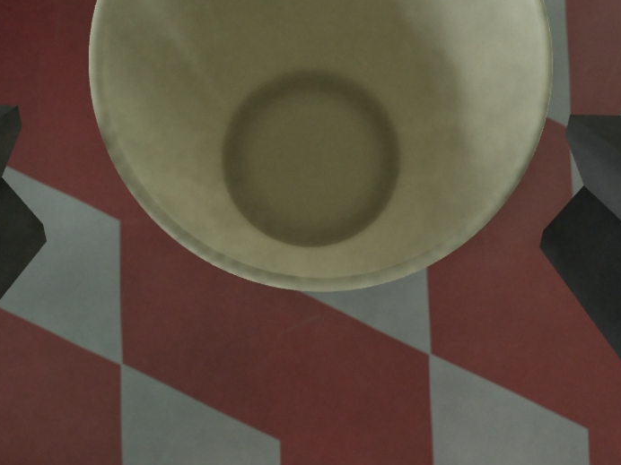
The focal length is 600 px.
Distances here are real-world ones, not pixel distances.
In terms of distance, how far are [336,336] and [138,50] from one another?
10.2 centimetres

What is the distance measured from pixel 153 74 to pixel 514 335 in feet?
0.408

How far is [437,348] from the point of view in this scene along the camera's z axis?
0.566ft

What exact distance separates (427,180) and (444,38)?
0.101 ft

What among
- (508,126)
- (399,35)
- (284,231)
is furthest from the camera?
(284,231)

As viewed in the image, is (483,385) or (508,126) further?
(483,385)

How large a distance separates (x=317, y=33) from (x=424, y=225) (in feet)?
0.209

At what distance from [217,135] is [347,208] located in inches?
1.64

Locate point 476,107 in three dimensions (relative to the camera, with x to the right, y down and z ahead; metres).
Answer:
(0.030, -0.023, 0.109)

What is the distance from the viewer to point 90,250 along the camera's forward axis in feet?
0.565

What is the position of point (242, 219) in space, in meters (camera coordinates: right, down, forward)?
(-0.018, -0.004, 0.158)

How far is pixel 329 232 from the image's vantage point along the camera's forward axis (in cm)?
17.0

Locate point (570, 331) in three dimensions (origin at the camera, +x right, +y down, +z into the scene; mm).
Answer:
(75, 29, 173)

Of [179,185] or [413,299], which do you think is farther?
[413,299]

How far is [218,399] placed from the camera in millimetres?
171

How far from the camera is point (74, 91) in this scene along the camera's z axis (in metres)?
0.174

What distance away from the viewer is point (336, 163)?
0.562ft

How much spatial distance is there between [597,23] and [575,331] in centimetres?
9.1

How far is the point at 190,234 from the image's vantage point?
3.29 inches

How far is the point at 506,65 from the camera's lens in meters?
0.096

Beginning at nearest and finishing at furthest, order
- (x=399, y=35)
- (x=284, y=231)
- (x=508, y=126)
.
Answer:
(x=508, y=126)
(x=399, y=35)
(x=284, y=231)

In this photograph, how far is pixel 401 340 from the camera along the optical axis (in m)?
0.172
